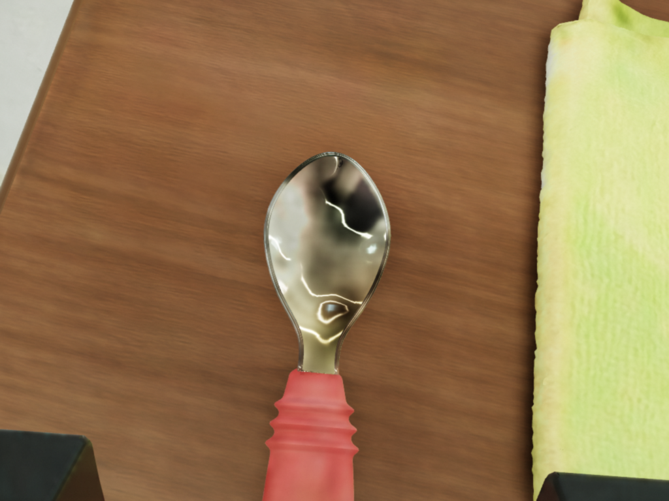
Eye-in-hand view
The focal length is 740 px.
distance from camera to the surface at (601,301) (inches)? Answer in a sentence. The camera is 8.0 inches from the surface at (601,301).
Distance from camera to the surface at (615,298): does it exceed 10 inches? no
What's the as-the-crow-flies distance from the spoon near (349,222) to the surface at (342,303) (inches)? Tell me briefly. Roughly 0.8 inches in a straight line.
